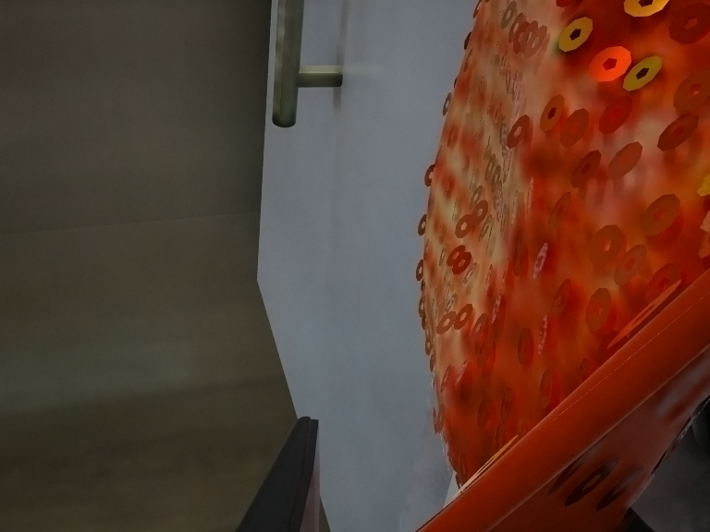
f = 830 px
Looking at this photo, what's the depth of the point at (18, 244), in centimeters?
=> The depth is 61.5 centimeters.
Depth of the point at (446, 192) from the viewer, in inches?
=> About 6.2 inches from the camera.
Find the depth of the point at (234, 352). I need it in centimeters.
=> Maybe 73.9 centimeters.
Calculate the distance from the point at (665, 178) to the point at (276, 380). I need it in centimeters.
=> Looks like 71.0 centimeters.
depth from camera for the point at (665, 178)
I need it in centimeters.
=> Looks like 8.1 centimeters.
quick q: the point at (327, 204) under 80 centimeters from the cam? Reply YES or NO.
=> YES
